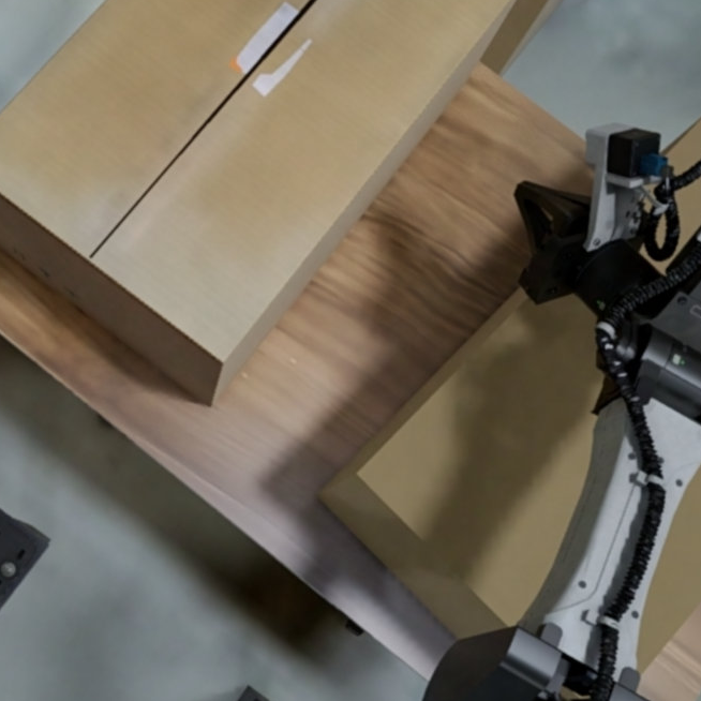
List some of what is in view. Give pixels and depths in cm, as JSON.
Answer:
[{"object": "brown cardboard box", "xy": [304, 79], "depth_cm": 88.0}]

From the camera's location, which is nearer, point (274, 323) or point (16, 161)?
point (16, 161)

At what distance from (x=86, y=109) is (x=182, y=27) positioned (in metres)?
0.117

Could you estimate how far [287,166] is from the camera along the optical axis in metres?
0.858

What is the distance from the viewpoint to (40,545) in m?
0.951

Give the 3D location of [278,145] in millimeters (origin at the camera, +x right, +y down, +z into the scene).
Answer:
(-63, -179, 861)

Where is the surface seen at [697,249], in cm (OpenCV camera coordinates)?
(23.4, -6.9, 69.2)

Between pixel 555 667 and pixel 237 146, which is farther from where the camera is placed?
pixel 237 146

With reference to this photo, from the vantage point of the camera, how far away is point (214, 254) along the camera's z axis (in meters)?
0.829

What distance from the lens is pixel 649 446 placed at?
2.088 feet

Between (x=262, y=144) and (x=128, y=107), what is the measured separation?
120mm

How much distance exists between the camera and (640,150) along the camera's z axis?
73.0cm

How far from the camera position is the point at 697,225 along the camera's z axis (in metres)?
0.922

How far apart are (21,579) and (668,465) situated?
615 millimetres

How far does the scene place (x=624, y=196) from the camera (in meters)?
0.757

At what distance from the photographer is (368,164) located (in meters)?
0.873

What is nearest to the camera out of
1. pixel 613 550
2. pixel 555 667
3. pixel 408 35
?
pixel 555 667

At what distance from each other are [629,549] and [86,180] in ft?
1.692
